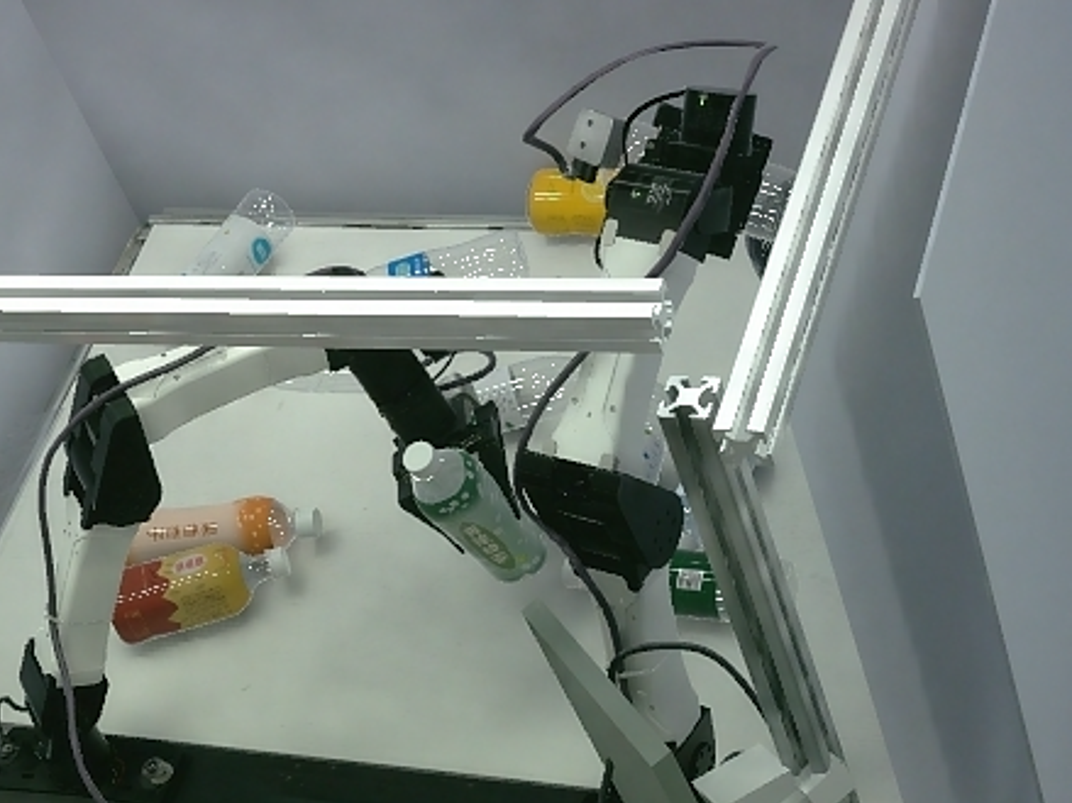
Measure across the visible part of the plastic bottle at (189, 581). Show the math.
Physical size ≈ 7.6 cm
Endpoints: (181, 551), (202, 624)
Size in the image = √((202 - 181)² + (624 - 551)²) = 76 px
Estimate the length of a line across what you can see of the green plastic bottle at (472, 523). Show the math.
Physical size ≈ 6.0 cm
Endpoints: (455, 541), (502, 494)
Size in the image = √((502 - 455)² + (541 - 494)²) = 66 px
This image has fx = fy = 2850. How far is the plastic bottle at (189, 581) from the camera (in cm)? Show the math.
Depth = focal length × physical size / size in the image = 2850 × 7.6 / 76 = 285.0 cm
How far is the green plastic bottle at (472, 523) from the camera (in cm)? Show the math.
Depth = focal length × physical size / size in the image = 2850 × 6.0 / 66 = 259.1 cm
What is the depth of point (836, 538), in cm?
175.5
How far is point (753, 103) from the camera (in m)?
2.253
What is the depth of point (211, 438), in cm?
304.9
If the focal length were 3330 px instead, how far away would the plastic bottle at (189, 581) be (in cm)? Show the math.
Depth = focal length × physical size / size in the image = 3330 × 7.6 / 76 = 333.0 cm
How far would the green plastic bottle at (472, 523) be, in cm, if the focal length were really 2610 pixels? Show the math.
Depth = focal length × physical size / size in the image = 2610 × 6.0 / 66 = 237.3 cm
